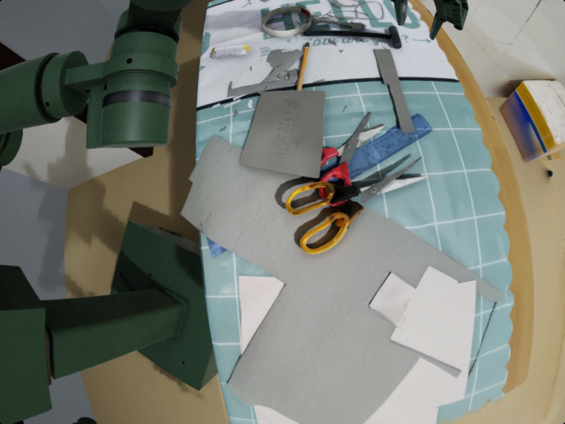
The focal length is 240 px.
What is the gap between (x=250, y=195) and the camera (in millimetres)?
291

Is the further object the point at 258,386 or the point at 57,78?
the point at 258,386

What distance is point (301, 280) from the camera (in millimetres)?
263

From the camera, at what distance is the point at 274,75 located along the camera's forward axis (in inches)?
12.63

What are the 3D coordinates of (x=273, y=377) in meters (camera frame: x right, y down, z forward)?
(-0.011, 0.201, 0.246)

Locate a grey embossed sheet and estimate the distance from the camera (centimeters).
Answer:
(289, 115), 29.4 centimeters

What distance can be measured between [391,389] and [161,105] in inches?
15.32

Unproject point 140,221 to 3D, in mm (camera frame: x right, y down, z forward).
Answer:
(-842, 59, 1274)

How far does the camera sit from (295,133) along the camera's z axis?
28.7 cm

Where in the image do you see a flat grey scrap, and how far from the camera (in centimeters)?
(294, 57), 32.1 centimeters

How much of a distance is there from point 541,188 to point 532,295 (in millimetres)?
1420

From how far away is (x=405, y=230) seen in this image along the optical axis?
0.25m

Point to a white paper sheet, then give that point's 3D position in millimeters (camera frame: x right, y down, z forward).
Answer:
(427, 311), at (167, 114, 228)

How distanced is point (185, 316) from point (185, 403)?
793 mm

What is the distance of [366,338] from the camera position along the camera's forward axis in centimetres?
23.8

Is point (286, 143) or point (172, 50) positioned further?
point (286, 143)

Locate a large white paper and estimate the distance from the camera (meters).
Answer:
(252, 293), 0.271 meters

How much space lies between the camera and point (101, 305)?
505mm

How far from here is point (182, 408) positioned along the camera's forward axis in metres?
1.02

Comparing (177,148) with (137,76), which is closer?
(137,76)

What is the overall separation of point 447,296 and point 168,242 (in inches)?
35.64

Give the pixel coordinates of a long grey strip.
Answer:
[406,121]
